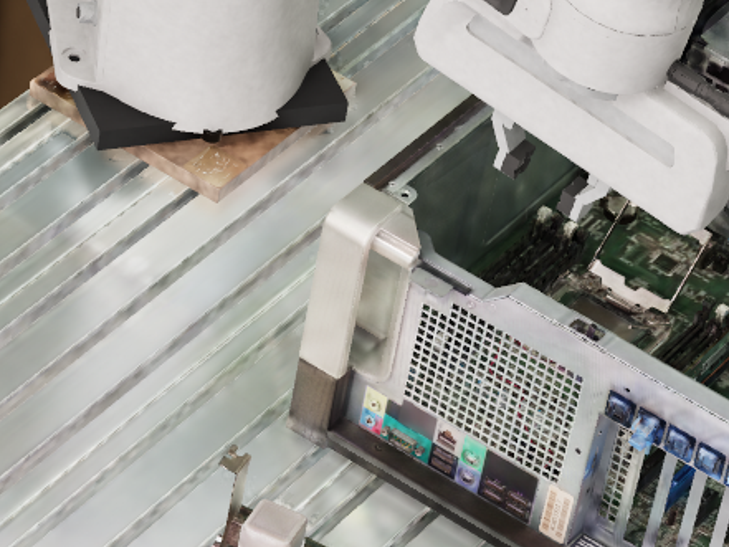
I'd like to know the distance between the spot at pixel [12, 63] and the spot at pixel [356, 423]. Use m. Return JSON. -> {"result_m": 1.53}
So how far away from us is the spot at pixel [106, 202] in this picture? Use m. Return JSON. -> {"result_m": 2.72}
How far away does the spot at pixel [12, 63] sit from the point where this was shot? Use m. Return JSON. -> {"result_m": 4.04}
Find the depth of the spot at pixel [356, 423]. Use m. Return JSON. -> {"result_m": 2.57}
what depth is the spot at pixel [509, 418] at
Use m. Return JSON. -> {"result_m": 2.59}
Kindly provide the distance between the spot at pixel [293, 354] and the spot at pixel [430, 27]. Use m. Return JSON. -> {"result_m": 0.30}
